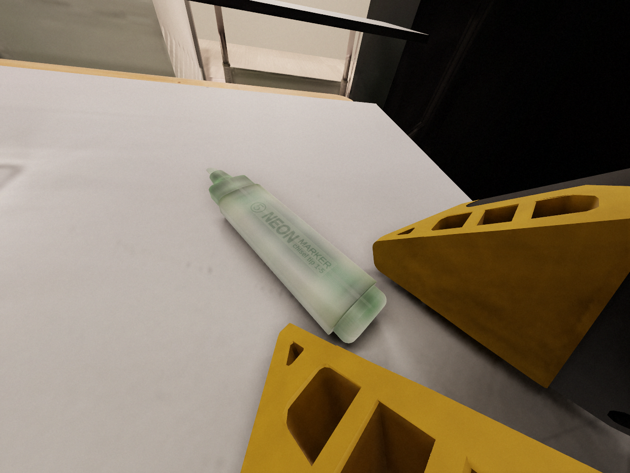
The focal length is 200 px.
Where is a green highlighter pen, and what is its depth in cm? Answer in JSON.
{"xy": [317, 278], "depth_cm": 7.1}
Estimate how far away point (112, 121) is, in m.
0.15
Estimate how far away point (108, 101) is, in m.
0.17
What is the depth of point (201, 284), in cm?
7.9
